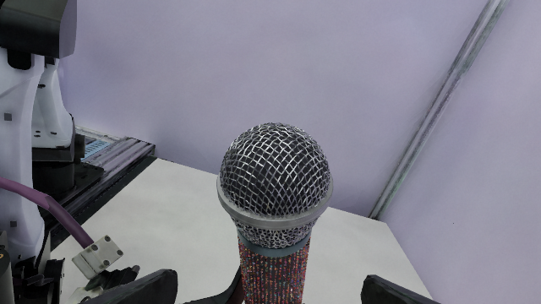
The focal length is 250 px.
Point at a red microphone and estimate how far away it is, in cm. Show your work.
Location: (255, 175)
Endpoints: (228, 213), (322, 213)
Span in the image = 322 - 228 = 94 px
Actual span ~ 3.7 cm
Distance from the camera = focal length * actual span / span in the image = 250 * 3.7 / 94 = 9.8 cm
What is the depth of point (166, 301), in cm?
9.1
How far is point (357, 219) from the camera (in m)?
0.735
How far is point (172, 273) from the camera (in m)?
0.098
